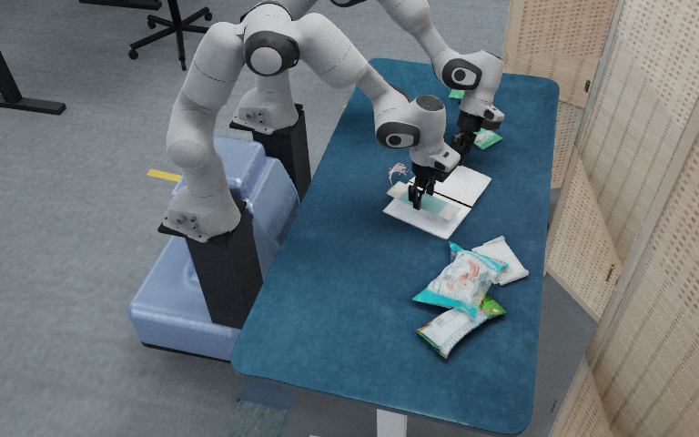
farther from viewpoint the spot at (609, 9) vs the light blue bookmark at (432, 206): the spot at (609, 9)
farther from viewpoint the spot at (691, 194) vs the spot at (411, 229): the spot at (411, 229)
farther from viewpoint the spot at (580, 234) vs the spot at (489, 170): the spot at (580, 234)
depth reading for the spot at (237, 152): 2.04 m
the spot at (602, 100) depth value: 2.05 m
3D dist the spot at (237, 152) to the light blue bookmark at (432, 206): 0.65 m
